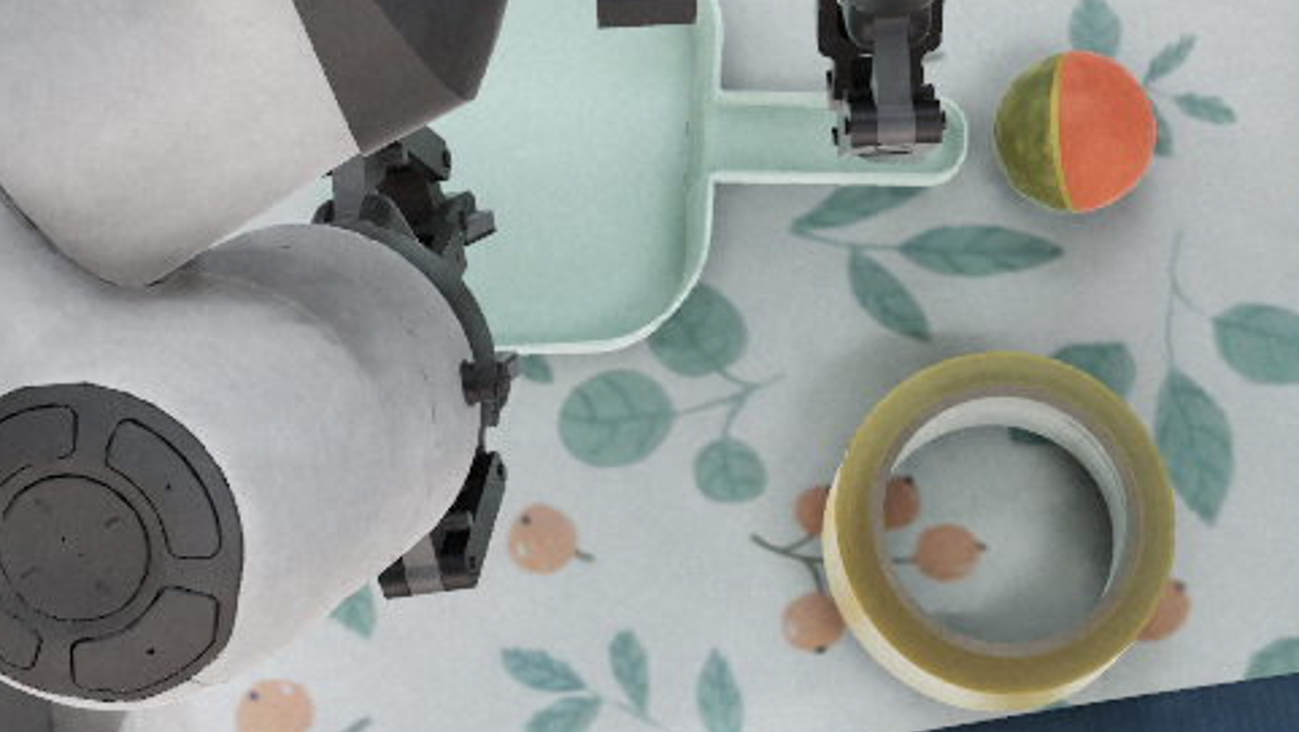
What's the actual width across the yellow tape roll @ (857, 536)?
(A) 0.17m
(B) 0.11m
B
Please report the distance between the lens and the yellow tape roll @ (857, 536).
(A) 0.56m
(B) 1.20m
(C) 0.82m
B
